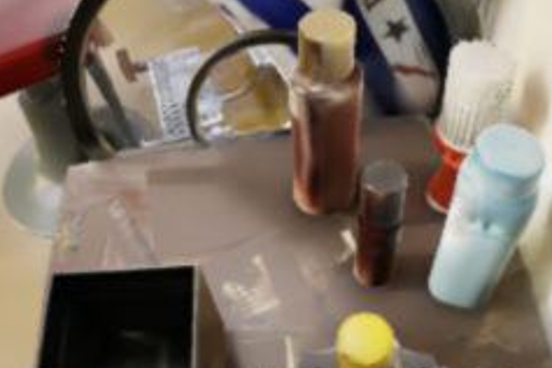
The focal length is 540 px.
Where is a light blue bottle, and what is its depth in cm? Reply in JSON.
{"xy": [462, 257], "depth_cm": 36.6}
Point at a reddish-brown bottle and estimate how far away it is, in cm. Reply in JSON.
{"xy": [317, 110], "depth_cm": 37.5}
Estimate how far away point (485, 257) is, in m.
0.357
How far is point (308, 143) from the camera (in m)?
0.405
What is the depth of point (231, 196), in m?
0.482
